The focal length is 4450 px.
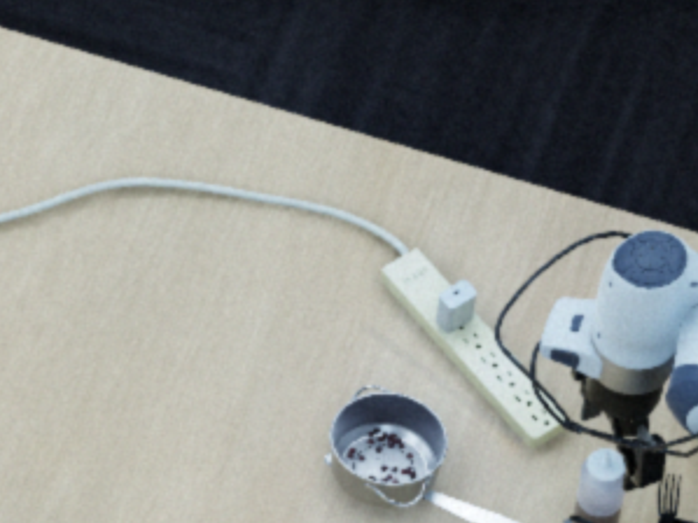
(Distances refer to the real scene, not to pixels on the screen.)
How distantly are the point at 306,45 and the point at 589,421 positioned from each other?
51.87 inches

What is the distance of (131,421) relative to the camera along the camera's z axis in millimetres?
4671

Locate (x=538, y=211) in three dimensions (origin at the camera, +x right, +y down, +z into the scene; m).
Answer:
(0.207, -0.055, 4.859)

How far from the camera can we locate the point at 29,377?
4.694m

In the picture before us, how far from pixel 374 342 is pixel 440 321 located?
0.247 feet

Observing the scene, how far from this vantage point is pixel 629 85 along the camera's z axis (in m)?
5.900

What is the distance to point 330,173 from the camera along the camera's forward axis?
4870 millimetres

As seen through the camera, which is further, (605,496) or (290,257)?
(290,257)

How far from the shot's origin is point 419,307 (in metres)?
4.751

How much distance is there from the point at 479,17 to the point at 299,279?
123.2 centimetres

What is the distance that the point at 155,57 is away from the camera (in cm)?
587.6

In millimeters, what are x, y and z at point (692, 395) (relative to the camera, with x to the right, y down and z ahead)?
(322, 126, 4165)

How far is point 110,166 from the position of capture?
15.935ft

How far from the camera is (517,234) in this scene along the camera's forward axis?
4.840m

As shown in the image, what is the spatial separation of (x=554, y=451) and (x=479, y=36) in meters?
1.346
